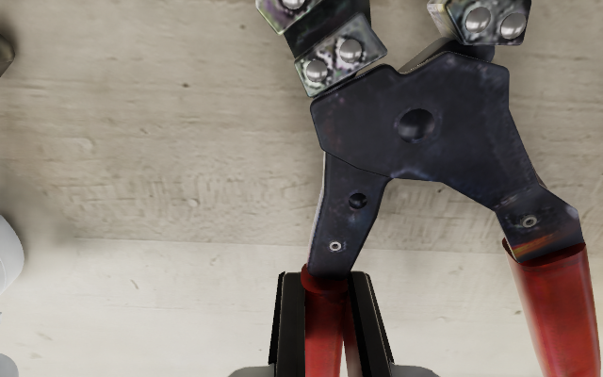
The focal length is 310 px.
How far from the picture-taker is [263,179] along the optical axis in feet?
0.37

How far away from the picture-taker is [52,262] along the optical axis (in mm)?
135

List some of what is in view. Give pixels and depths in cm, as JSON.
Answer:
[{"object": "red handled pliers", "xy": [415, 112], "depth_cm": 6.0}]

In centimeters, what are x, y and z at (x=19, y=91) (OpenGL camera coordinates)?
(-8.9, 3.0, -9.7)

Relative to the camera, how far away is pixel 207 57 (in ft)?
0.30

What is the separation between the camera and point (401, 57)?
92 mm

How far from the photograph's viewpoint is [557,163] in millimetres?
110

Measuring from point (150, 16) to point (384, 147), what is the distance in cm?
7.5

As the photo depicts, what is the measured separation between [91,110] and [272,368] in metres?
0.10

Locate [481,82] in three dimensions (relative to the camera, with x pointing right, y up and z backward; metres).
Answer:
(0.033, 0.019, -0.057)

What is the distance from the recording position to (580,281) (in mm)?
79

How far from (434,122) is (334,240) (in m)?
0.04

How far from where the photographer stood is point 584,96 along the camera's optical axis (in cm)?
9.8

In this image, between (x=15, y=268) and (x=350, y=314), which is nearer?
(x=350, y=314)

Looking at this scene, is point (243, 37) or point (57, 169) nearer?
point (243, 37)

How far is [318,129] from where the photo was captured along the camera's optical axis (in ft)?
0.20

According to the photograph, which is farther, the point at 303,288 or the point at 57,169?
the point at 57,169

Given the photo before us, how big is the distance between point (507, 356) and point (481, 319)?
0.131 feet
